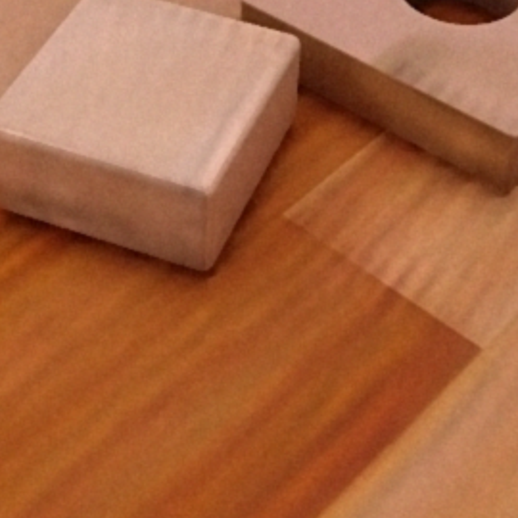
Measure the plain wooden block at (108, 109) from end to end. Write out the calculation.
Physical span ~ 3.2 cm
Edges: (15, 80), (270, 160)
Span in the image = sqrt((270 - 15)**2 + (160 - 80)**2) = 267 px
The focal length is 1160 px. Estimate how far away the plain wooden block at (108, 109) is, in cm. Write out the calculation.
Distance from the camera = focal length * physical span / span in the image = 1160 * 3.2 / 267 = 13.9 cm
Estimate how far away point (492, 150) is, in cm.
14.4
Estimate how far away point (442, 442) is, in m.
0.123
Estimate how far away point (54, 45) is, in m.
0.143
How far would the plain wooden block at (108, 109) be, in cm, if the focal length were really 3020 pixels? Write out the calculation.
Distance from the camera = focal length * physical span / span in the image = 3020 * 3.2 / 267 = 36.2 cm
